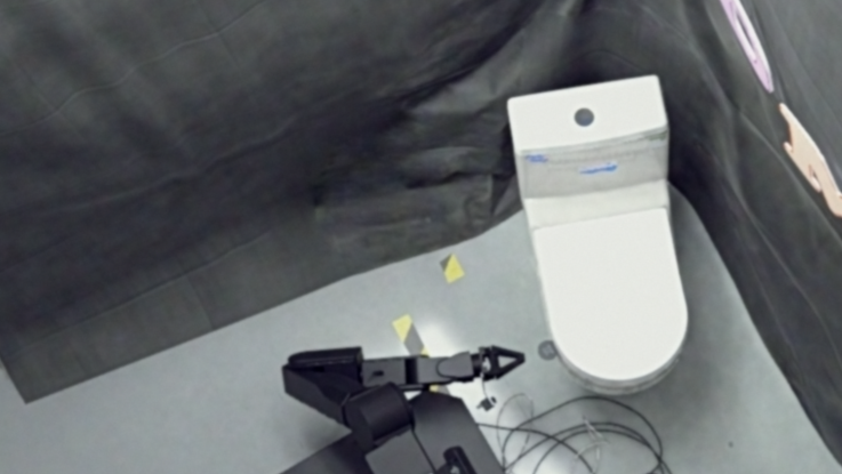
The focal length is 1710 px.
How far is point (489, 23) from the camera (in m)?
3.79
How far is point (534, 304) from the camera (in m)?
4.36
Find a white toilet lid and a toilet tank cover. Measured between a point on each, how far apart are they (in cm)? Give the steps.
White toilet lid: pixel (601, 319), depth ≈ 387.8 cm
Toilet tank cover: pixel (624, 102), depth ≈ 378.7 cm
Gap in the image plane ≈ 49.1 cm
Depth gap = 387.8 − 378.7 = 9.1 cm
Total distance = √(gap in the image plane² + depth gap²) = √(49.1² + 9.1²) = 49.9 cm
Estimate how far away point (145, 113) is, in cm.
348.3
